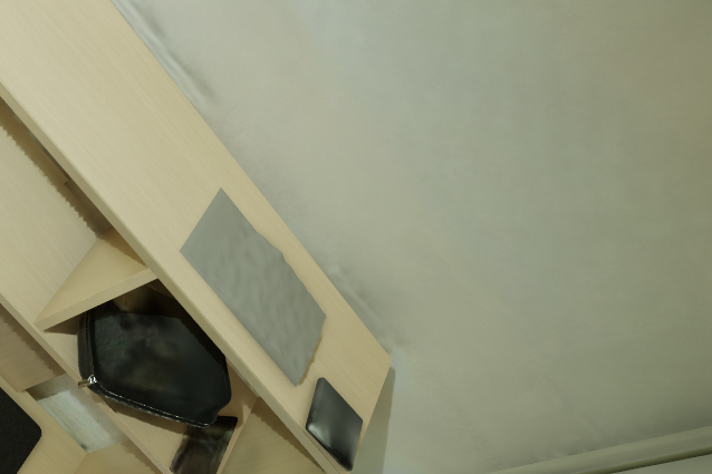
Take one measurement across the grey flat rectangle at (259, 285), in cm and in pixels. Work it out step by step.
Real size ≈ 24.6 cm
Opposite edges: (201, 217), (313, 348)
Size in the image = √((313 − 201)² + (348 − 217)²) = 172 px
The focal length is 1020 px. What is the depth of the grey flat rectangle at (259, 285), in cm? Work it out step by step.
Distance from the camera = focal length × real size ÷ size in the image = 1020 × 24.6 ÷ 172 = 145.9 cm
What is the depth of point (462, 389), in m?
1.66
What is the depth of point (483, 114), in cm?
133.0
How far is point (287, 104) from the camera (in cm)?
141.9
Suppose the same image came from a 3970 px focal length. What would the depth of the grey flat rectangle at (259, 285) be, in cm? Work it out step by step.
Distance from the camera = focal length × real size ÷ size in the image = 3970 × 24.6 ÷ 172 = 567.8 cm
